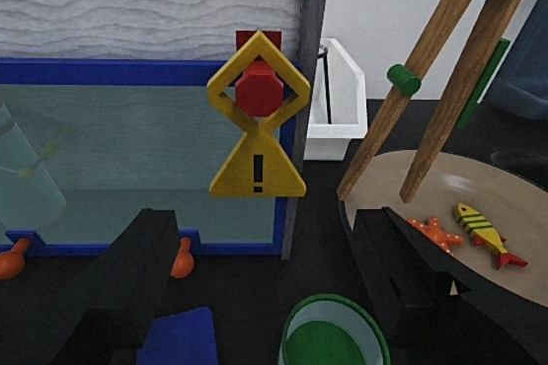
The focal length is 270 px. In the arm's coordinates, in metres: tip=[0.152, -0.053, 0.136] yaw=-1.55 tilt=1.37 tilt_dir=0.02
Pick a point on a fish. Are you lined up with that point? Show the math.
Fish: pixel (472, 219)
Going straight down, the gripper lands at: (260, 346)
Error right in the image ≈ 0.203 m
Error up in the image ≈ 0.099 m
Image right, in the arm's axes = (cos(yaw), sin(yaw)) = (cos(-1.55), sin(-1.55)) = (0.021, -1.000)
Image up, in the arm's axes = (-sin(yaw), cos(yaw)) = (1.000, 0.021)
Move = error right × image right + error up × image up = 0.203 × (0.021, -1.000) + 0.099 × (1.000, 0.021) = (0.103, -0.201) m
Target = tip + move = (0.152, -0.053) + (0.103, -0.201) = (0.255, -0.254) m
Length of the move = √(0.103² + (-0.201)²) = 0.226 m
Lined up (within 0.02 m)? 0.226 ≥ 0.02, so no
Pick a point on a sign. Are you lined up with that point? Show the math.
Sign: pixel (261, 155)
Going straight down, the gripper lands at: (260, 346)
Error right in the image ≈ -0.002 m
Error up in the image ≈ 0.050 m
Image right, in the arm's axes = (cos(yaw), sin(yaw)) = (cos(-1.55), sin(-1.55)) = (0.021, -1.000)
Image up, in the arm's axes = (-sin(yaw), cos(yaw)) = (1.000, 0.021)
Move = error right × image right + error up × image up = -0.002 × (0.021, -1.000) + 0.050 × (1.000, 0.021) = (0.050, 0.003) m
Target = tip + move = (0.152, -0.053) + (0.050, 0.003) = (0.202, -0.050) m
Length of the move = √(0.050² + 0.003²) = 0.050 m
Lined up (within 0.02 m)? 0.050 ≥ 0.02, so no
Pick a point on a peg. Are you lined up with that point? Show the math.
Peg: pixel (263, 93)
Going straight down, the gripper lands at: (260, 346)
Error right in the image ≈ -0.001 m
Error up in the image ≈ 0.029 m
Image right, in the arm's axes = (cos(yaw), sin(yaw)) = (cos(-1.55), sin(-1.55)) = (0.021, -1.000)
Image up, in the arm's axes = (-sin(yaw), cos(yaw)) = (1.000, 0.021)
Move = error right × image right + error up × image up = -0.001 × (0.021, -1.000) + 0.029 × (1.000, 0.021) = (0.029, 0.002) m
Target = tip + move = (0.152, -0.053) + (0.029, 0.002) = (0.181, -0.051) m
Length of the move = √(0.029² + 0.002²) = 0.029 m
Lined up (within 0.02 m)? 0.029 ≥ 0.02, so no
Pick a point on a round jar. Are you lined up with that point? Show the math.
Round jar: pixel (317, 344)
Going straight down, the gripper lands at: (260, 346)
Error right in the image ≈ 0.043 m
Error up in the image ≈ 0.001 m
Image right, in the arm's axes = (cos(yaw), sin(yaw)) = (cos(-1.55), sin(-1.55)) = (0.021, -1.000)
Image up, in the arm's axes = (-sin(yaw), cos(yaw)) = (1.000, 0.021)
Move = error right × image right + error up × image up = 0.043 × (0.021, -1.000) + 0.001 × (1.000, 0.021) = (0.002, -0.043) m
Target = tip + move = (0.152, -0.053) + (0.002, -0.043) = (0.154, -0.096) m
Length of the move = √(0.002² + (-0.043)²) = 0.043 m
Lined up (within 0.02 m)? 0.043 ≥ 0.02, so no
